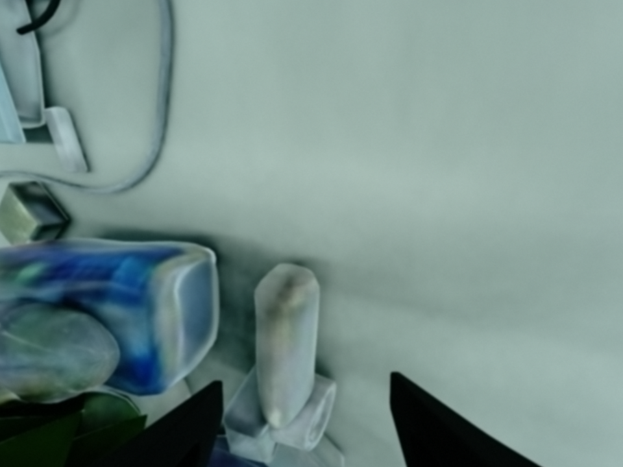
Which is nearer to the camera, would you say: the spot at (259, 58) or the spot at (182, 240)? the spot at (259, 58)
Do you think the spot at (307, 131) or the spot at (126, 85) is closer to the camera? the spot at (307, 131)
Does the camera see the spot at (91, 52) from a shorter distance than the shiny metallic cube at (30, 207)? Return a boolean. true
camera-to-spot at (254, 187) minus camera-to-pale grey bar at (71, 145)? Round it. about -0.02 metres
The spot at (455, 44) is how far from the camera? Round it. about 0.08 metres
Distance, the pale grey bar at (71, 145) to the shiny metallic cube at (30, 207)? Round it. about 0.07 metres
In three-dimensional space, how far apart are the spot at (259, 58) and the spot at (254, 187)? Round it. about 0.07 metres
